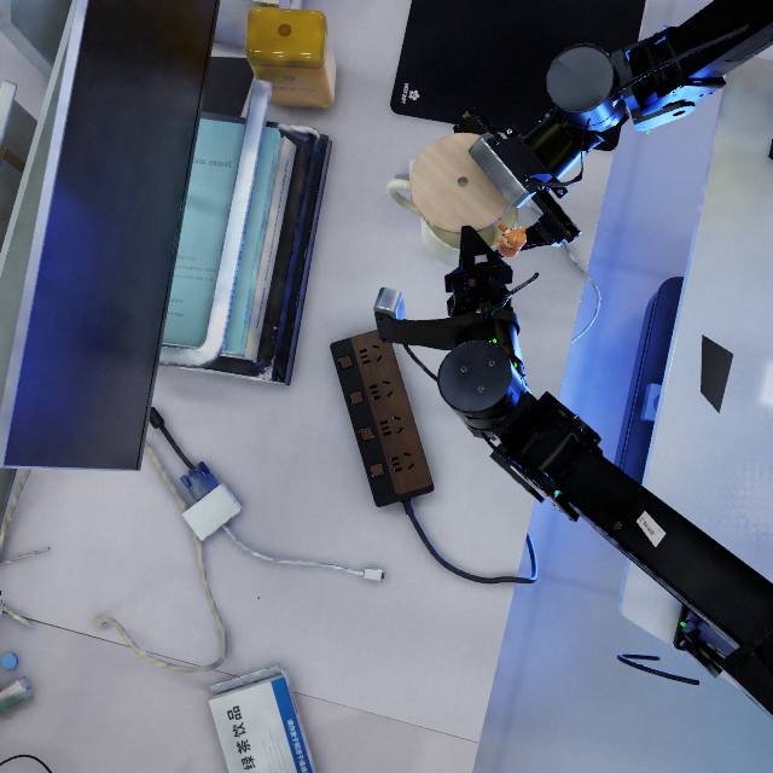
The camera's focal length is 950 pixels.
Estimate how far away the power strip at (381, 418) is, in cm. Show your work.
Real span: about 20.8 cm
Edge pixels: (357, 334), (410, 514)
Span in pixels = sqrt((410 - 357)^2 + (514 - 334)^2) = 188 px
Depth = focal length * real span / span in pixels = 950 * 20.8 / 188 = 105.1 cm
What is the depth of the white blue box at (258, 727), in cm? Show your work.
Real span: about 9.0 cm
Edge pixels: (219, 739), (299, 716)
Span in pixels = sqrt((299 - 219)^2 + (739 - 716)^2) = 83 px
Depth = focal length * real span / span in pixels = 950 * 9.0 / 83 = 103.0 cm
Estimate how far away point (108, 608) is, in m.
1.068
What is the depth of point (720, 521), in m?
1.059
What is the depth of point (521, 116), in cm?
110.4
